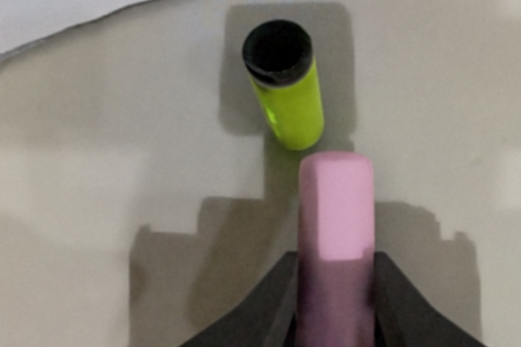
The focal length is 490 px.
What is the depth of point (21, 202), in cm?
15.5
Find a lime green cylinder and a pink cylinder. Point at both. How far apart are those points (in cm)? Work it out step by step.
Lime green cylinder: at (273, 55), depth: about 13.1 cm
Pink cylinder: at (333, 307), depth: about 9.8 cm
Offset across the image: about 5.9 cm
Depth offset = 13.1 - 9.8 = 3.3 cm
Distance = sqrt(offset across the image^2 + depth offset^2) = sqrt(5.9^2 + 3.3^2) = 6.8 cm
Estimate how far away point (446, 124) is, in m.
0.158
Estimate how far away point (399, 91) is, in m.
0.163
